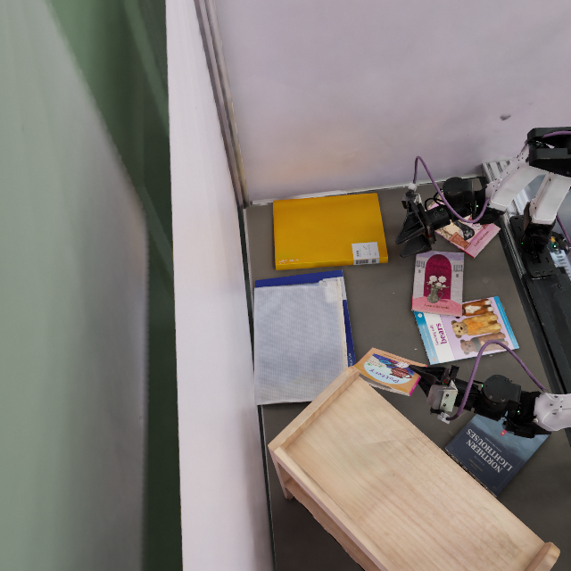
Which one's further back, the yellow binder seen at (318, 219) or the spot at (169, 54)?

the yellow binder seen at (318, 219)

The orange pottery book seen at (393, 377) closer than 7 feet to the lens? Return a boolean.

true

What's the 3D distance the orange pottery book seen at (393, 377) to the spot at (255, 141), in feet?

2.5 feet

Could you check which is nearer to the camera, the translucent binder seen at (296, 370) or the wooden shelf seen at (371, 516)?

the wooden shelf

Now determine: the spot at (407, 14) or the blue binder seen at (268, 283), which is farther from the camera?

the blue binder seen at (268, 283)

How far is the spot at (255, 141) from me, looking through this camera, in feet?

5.2 feet

